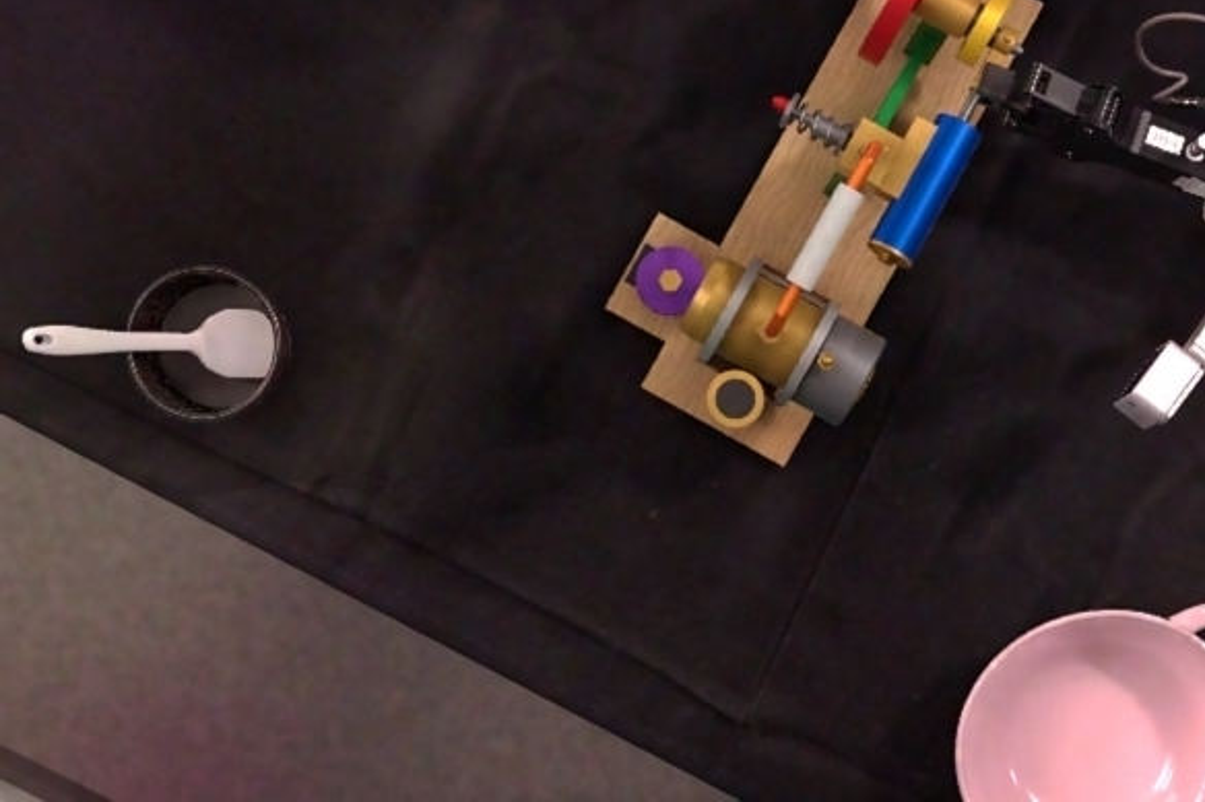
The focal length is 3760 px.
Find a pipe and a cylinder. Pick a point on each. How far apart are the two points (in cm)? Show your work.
Pipe: pixel (844, 196), depth: about 203.6 cm
Cylinder: pixel (921, 196), depth: about 210.1 cm
Gap in the image plane: about 4.4 cm
Depth gap = 210.1 - 203.6 = 6.5 cm
Distance = sqrt(gap in the image plane^2 + depth gap^2) = sqrt(4.4^2 + 6.5^2) = 7.8 cm
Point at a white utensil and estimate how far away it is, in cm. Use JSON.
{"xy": [240, 332], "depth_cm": 216.1}
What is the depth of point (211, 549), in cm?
293.5
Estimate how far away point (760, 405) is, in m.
2.013
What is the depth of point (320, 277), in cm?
220.3
